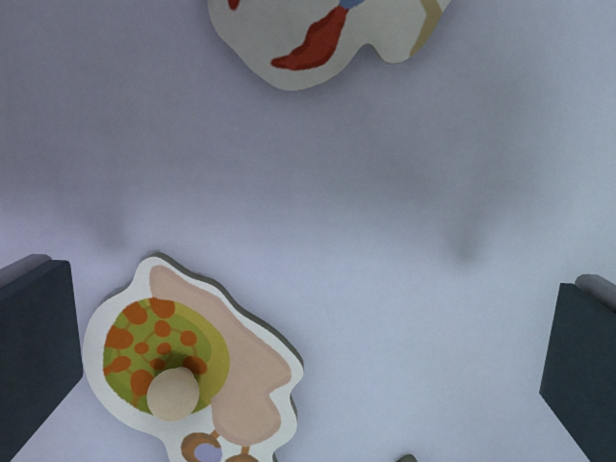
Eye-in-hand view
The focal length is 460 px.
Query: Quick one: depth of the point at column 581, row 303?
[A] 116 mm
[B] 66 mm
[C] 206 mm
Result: B
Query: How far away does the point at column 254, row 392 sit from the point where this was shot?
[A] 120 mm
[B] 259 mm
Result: A
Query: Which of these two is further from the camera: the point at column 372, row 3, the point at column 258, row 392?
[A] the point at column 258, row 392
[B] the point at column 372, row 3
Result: A
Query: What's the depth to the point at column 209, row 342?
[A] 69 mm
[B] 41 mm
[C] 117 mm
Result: C
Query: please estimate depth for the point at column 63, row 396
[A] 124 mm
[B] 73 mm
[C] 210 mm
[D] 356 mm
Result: B
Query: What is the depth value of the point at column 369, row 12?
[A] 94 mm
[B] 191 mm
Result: A
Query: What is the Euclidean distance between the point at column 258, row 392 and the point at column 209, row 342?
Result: 19 mm.
